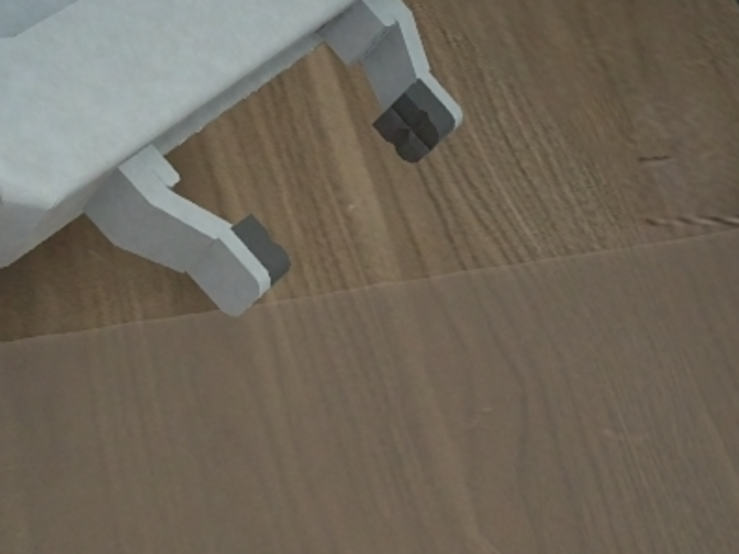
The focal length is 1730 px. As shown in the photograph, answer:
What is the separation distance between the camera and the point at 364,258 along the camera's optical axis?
0.773 m

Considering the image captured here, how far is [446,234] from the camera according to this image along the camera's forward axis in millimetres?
783

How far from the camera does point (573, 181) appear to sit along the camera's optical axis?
31.75 inches

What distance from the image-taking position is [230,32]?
456 mm

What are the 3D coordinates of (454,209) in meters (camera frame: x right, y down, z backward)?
(0.039, -0.031, -0.793)

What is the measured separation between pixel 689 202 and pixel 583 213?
0.050m

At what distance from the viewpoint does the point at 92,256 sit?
30.28 inches

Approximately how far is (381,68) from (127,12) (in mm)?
101

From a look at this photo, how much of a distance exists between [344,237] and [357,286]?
29mm

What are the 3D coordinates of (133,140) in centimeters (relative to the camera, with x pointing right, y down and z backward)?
(-5.8, -3.3, -42.1)

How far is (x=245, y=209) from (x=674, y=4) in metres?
0.257

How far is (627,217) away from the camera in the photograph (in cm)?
79.3

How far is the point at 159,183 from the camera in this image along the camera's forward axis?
42.8 cm

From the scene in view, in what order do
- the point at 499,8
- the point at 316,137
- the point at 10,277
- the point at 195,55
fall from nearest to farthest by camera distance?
the point at 195,55
the point at 10,277
the point at 316,137
the point at 499,8

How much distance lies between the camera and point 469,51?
86.2 cm

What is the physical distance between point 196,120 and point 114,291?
0.292 meters

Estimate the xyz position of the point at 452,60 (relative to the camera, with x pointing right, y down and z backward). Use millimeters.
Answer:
(41, -107, -858)

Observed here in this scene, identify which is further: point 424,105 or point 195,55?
point 424,105

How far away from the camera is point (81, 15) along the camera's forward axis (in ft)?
1.411

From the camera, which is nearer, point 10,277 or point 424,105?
point 424,105

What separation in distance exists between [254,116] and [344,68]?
5.5cm

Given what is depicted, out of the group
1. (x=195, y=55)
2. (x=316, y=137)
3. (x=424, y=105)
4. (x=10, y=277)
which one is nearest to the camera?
(x=195, y=55)

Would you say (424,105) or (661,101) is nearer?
(424,105)
